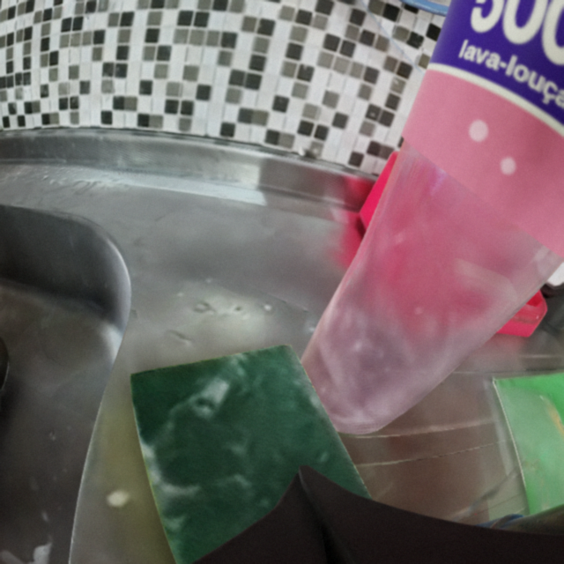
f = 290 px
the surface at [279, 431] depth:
10 cm
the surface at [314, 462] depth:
10 cm
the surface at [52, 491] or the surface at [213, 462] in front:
the surface at [213, 462]
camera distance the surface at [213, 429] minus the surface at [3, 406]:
-6 cm
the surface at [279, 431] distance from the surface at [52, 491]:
19 cm
